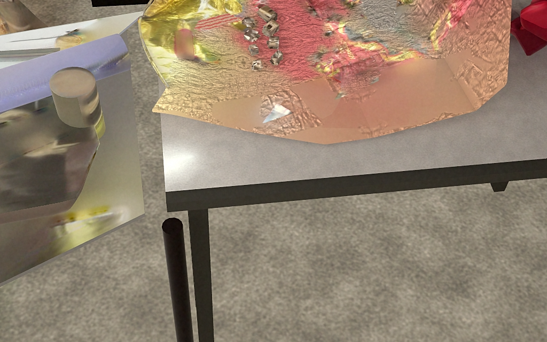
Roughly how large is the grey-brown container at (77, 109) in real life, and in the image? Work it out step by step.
Physical span ~ 12.1 cm
Edges: (69, 67), (82, 127)
Apparent span = sqrt((82 - 69)**2 + (127 - 67)**2) = 61 px
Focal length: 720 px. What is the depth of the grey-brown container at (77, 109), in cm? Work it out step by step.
Distance = focal length * physical span / apparent span = 720 * 12.1 / 61 = 142.8 cm
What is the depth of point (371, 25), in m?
1.68
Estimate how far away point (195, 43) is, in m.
1.59
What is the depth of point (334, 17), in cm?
170.5
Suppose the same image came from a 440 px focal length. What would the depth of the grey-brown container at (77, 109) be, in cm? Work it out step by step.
Distance = focal length * physical span / apparent span = 440 * 12.1 / 61 = 87.3 cm
